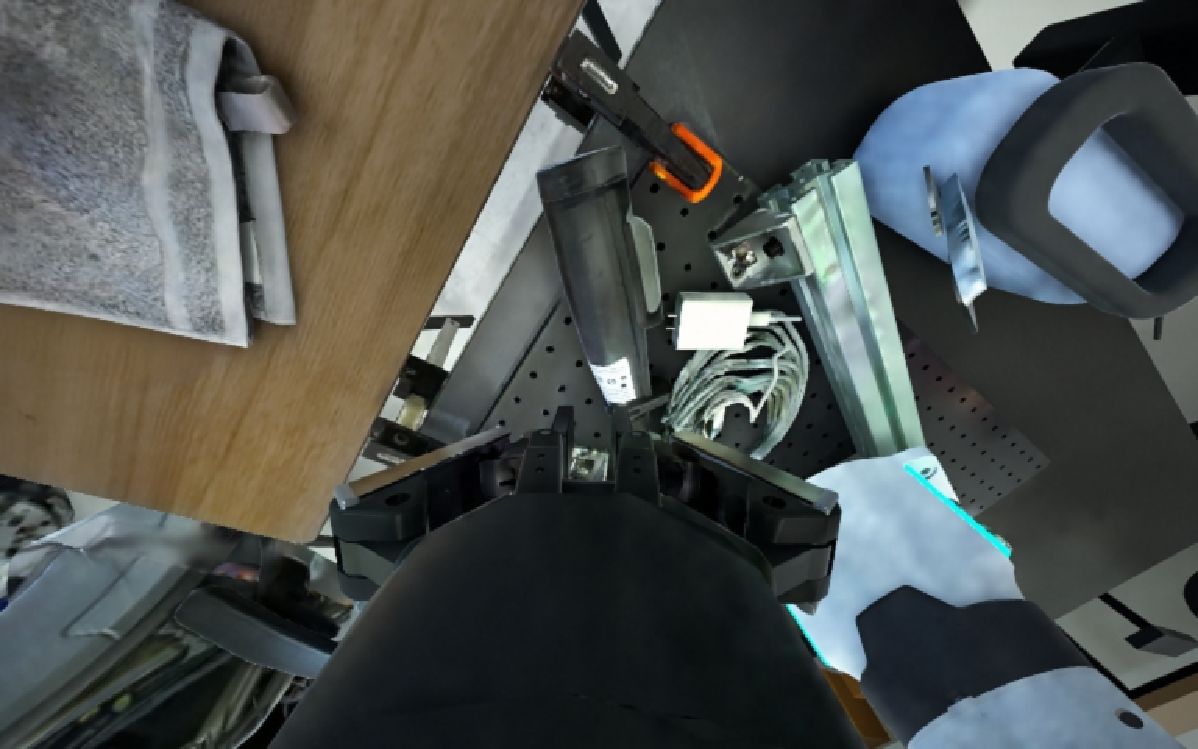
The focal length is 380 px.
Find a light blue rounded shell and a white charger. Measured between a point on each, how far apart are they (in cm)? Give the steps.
Light blue rounded shell: at (986, 188), depth ≈ 17.0 cm
White charger: at (716, 320), depth ≈ 25.7 cm
Gap in the image plane ≈ 10.6 cm
Depth gap = 25.7 - 17.0 = 8.7 cm
Straight-line distance = √(gap in the image plane² + depth gap²) = √(10.6² + 8.7²) = 13.7 cm
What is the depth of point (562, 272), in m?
0.22
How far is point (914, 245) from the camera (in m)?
0.29
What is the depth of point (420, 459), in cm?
11.6
